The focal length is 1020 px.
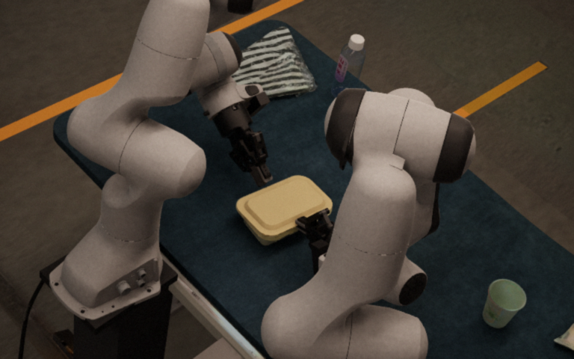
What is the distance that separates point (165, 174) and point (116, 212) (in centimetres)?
16.6

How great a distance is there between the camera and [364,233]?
1.411m

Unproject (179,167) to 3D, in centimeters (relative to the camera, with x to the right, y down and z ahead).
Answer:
(-18.0, -2.1, 169.4)

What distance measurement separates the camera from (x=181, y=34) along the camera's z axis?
1.626m

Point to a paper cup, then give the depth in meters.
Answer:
(503, 295), 2.073 meters

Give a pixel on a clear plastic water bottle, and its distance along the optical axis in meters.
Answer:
(350, 71), 2.368 meters

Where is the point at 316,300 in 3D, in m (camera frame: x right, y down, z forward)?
(0.043, 0.177, 1.492)

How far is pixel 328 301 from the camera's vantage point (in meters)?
1.479

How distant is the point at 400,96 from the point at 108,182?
1.927 feet

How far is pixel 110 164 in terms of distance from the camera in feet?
5.678

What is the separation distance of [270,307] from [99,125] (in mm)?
436

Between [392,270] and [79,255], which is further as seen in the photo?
[79,255]

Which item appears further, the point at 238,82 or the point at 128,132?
the point at 238,82

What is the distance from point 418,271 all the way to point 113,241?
55.8 centimetres

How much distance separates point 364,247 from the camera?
4.658 ft

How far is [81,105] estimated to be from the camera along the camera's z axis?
5.719ft

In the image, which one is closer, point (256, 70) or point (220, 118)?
point (220, 118)

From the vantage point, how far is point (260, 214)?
6.821 feet

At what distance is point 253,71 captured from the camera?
2.436 metres
